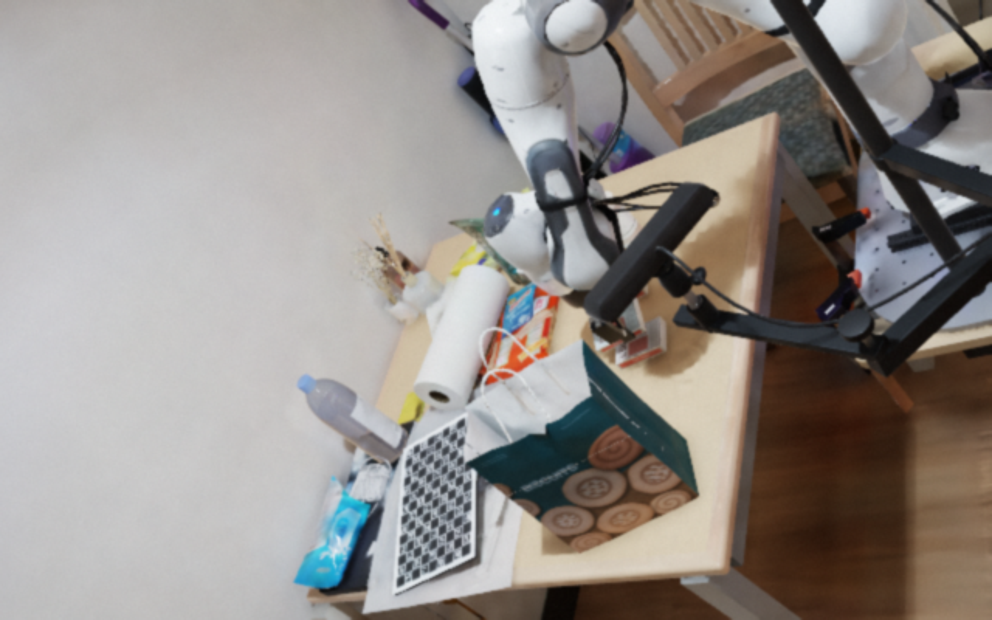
Input: For my lab report, what is the width of the green paper bag at (588, 468)?
(A) 0.23 meters
(B) 0.45 meters
(C) 0.12 meters
(D) 0.89 meters
Output: A
Input: Camera-to-white paper towel roll at (479, 310) range?
(A) 0.43 meters
(B) 0.91 meters
(C) 1.95 meters
Output: C
Input: Estimate the clear bottle at (351, 414)'s real width, not how big it looks in the image.
(A) 0.15 meters
(B) 0.08 meters
(C) 0.28 meters
(D) 0.53 meters
Output: B
Input: What's the z-distance of the clear bottle at (351, 414) from the camera?
(A) 0.87 meters
(B) 1.27 meters
(C) 0.60 meters
(D) 1.86 meters
Output: D
Input: Estimate the physical length of the blue wipes packet at (354, 513) from the picture.
(A) 0.39 meters
(B) 0.18 meters
(C) 0.26 meters
(D) 0.57 meters
Output: B
